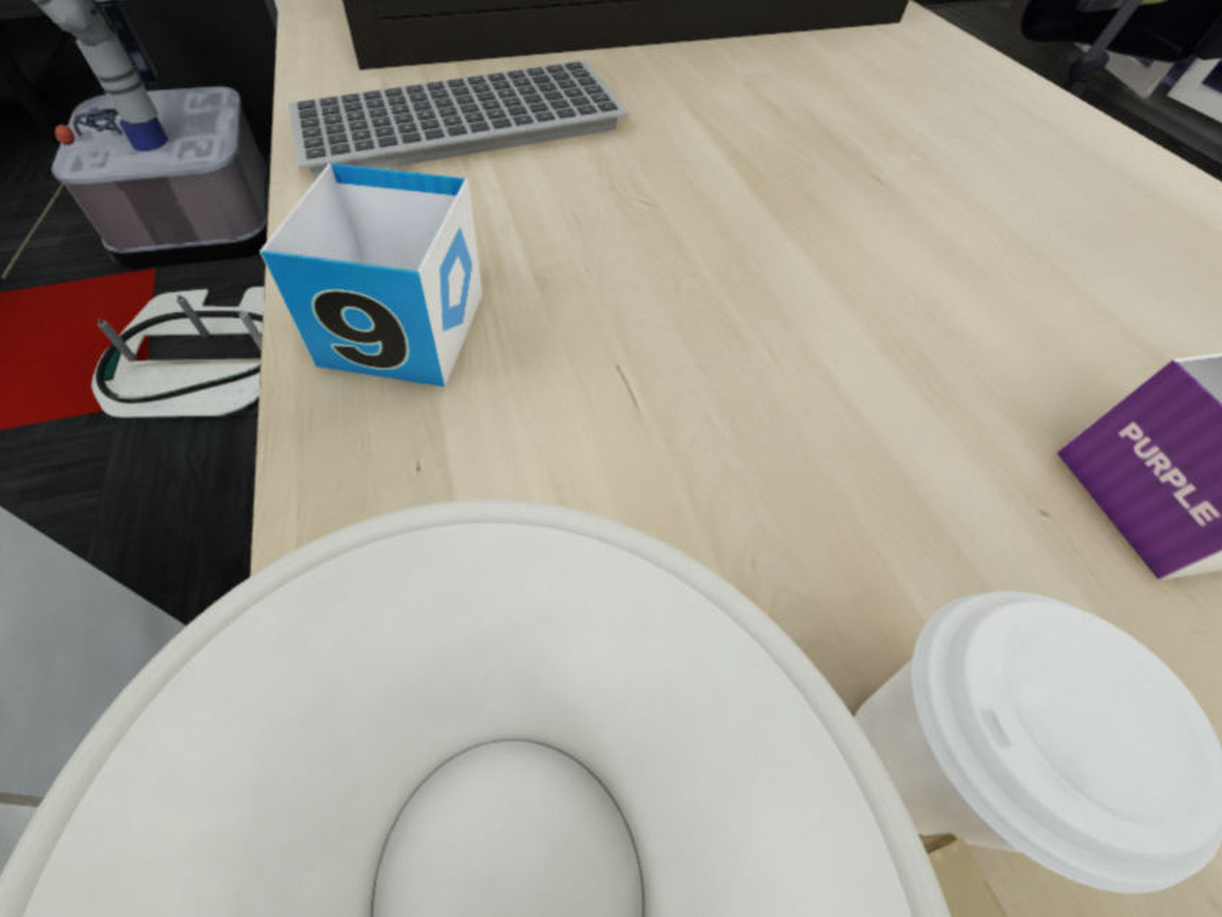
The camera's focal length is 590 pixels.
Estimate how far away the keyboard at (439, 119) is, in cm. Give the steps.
True size ≈ 30.0 cm
Opposite edges: (294, 142), (612, 93)
Size in the image = √((612 − 294)² + (142 − 93)²) = 322 px
Distance = focal length × true size / size in the image = 590 × 30.0 / 322 = 55.0 cm
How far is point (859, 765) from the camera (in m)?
0.062
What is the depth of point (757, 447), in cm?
35.0
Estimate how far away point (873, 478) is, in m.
0.336
